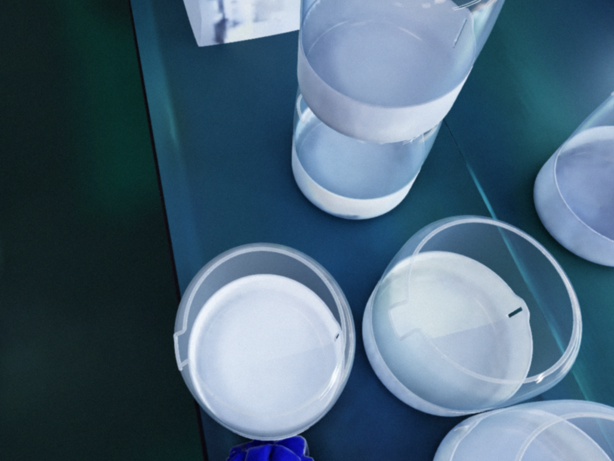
Q1. Edge to edge, how wide is the clear white container located at (287,362) in cm? Number only.
A1. 16.7

Q2. Along the viewing direction, how far away is the clear white container located at (287,362) in cm? Number only.
A2. 63.7

